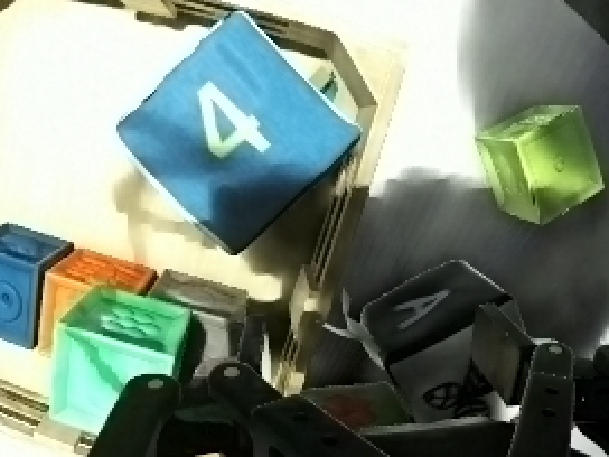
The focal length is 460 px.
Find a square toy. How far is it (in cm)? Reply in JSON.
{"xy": [245, 108], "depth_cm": 18.4}
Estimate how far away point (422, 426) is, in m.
0.089
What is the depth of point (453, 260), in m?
0.281
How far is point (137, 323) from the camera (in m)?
0.205
